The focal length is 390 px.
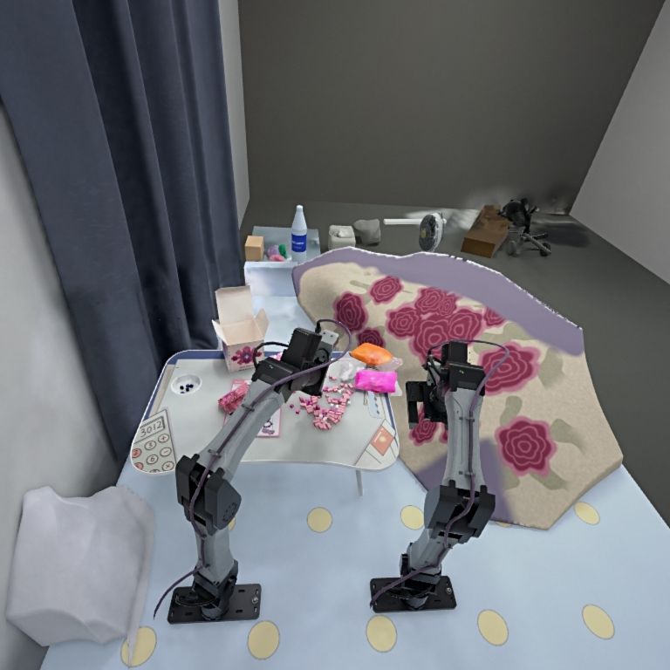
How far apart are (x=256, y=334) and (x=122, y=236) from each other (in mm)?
427

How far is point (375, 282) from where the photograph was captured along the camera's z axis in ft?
5.511

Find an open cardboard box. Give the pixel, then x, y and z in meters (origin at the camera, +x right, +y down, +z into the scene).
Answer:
(241, 355), at (-0.259, 0.057, 1.077)

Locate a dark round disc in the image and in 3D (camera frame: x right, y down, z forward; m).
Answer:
(426, 233), at (0.584, -0.651, 2.495)

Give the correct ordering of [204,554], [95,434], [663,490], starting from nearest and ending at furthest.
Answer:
[204,554], [95,434], [663,490]

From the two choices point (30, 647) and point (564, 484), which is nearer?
point (30, 647)

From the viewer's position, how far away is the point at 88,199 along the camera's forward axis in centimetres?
81.1

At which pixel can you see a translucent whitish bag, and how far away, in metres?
(347, 372), 1.113 metres

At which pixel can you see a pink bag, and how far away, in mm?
[368,379], 1088 mm

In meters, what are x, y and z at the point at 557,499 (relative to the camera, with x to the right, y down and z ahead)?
(0.643, 0.474, 1.123)

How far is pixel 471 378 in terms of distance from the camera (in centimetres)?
73.9

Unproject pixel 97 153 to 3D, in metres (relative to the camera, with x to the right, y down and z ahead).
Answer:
(-0.478, -0.364, 0.783)

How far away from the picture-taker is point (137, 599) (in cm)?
88.4

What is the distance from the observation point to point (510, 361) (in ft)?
4.441

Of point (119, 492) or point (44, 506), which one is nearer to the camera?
point (44, 506)

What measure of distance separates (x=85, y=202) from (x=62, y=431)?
1.638ft

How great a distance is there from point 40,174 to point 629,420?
2411mm

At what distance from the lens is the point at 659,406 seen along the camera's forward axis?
198.5 cm

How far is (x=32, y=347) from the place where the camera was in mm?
762

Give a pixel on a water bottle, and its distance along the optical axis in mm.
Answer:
(300, 235), 1924 mm

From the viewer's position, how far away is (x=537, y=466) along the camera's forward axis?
114.9 centimetres

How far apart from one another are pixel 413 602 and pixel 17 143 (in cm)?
122.8

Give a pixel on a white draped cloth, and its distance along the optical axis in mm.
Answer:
[102,561], 818 mm
